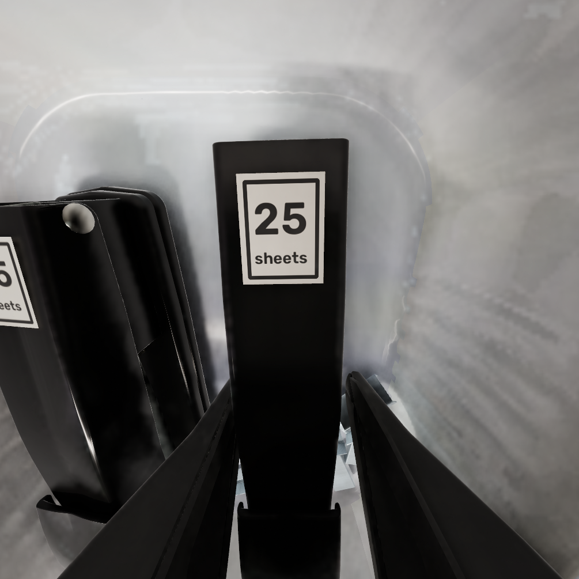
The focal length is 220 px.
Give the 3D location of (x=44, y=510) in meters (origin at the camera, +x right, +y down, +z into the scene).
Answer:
(-0.070, 0.063, 0.062)

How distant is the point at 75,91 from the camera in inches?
2.43

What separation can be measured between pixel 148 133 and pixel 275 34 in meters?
0.045

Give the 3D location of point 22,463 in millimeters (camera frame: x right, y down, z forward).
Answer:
(-95, 62, 78)

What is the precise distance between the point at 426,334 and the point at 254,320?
0.070 meters

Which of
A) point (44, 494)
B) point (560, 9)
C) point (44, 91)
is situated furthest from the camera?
point (44, 494)

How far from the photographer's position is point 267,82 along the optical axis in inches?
2.42

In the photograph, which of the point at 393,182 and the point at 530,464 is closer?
the point at 530,464

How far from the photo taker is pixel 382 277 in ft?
0.285

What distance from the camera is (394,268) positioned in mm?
85

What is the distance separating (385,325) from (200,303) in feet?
0.257

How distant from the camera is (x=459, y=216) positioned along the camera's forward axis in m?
0.066

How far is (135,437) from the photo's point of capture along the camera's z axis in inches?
2.69

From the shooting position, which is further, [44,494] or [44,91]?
[44,494]

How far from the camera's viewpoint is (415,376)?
91 millimetres

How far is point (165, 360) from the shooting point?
0.275 feet

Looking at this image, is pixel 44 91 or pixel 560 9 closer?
pixel 560 9

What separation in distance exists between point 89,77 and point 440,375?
5.54 inches

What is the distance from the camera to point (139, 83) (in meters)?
0.061

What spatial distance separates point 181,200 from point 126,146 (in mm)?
21

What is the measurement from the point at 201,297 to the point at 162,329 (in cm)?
1.8

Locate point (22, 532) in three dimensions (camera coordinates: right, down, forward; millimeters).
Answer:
(-95, 86, 78)

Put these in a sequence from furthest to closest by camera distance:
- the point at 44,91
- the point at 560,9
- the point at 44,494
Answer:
1. the point at 44,494
2. the point at 44,91
3. the point at 560,9
